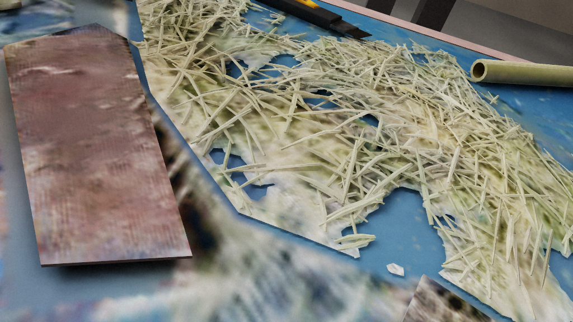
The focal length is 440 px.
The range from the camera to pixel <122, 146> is 234mm.
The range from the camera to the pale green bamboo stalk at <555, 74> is 445mm.
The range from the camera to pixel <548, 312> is 231mm.
